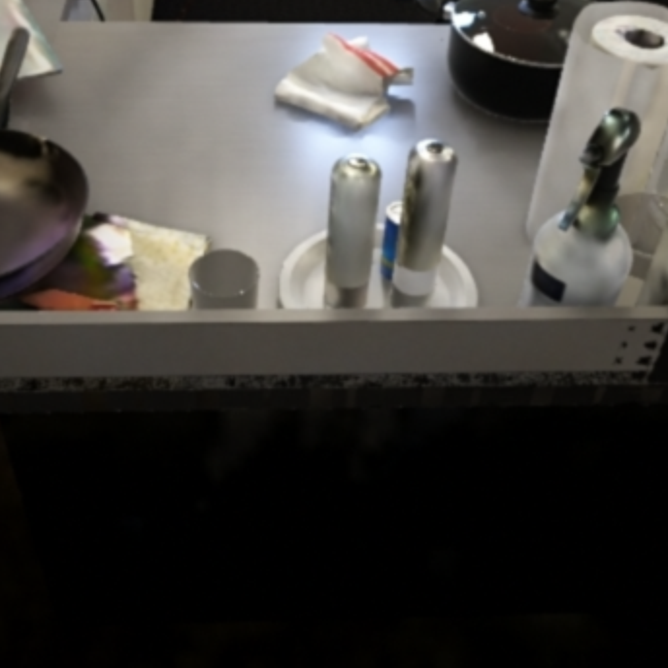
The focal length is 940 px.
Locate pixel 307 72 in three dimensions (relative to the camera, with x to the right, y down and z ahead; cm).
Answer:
(-3.9, -39.5, 140.1)

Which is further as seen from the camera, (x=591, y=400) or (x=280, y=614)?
(x=280, y=614)

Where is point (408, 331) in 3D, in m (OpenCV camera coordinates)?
(0.077, -0.003, 0.975)

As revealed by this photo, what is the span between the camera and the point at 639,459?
1.395 m

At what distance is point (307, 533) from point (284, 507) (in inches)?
3.14

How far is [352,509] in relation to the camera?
144.2cm

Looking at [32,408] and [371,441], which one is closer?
[32,408]

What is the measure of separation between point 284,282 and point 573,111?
0.375 metres

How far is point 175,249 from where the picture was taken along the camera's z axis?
3.679ft

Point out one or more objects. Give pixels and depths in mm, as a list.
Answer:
- white striped towel (331, 78): 1397 mm
- grinder (418, 284): 1041 mm
- black pot (498, 86): 1326 mm

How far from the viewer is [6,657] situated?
172.1 centimetres

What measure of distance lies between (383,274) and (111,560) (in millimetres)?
705

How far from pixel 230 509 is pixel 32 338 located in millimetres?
561

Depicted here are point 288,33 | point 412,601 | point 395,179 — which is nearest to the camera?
point 395,179

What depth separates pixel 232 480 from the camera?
1.368 meters

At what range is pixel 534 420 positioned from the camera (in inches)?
51.66

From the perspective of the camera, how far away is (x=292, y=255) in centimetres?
111.5

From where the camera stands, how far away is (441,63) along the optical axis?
1482mm
